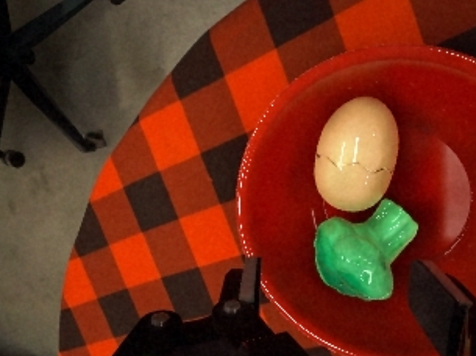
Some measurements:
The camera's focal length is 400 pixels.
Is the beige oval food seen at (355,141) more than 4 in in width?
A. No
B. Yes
A
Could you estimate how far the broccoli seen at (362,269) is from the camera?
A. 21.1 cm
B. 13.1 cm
A
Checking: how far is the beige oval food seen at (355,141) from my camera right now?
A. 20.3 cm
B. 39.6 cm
A
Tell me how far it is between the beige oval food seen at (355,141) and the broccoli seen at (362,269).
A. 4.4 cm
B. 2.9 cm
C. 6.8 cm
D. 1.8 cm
C
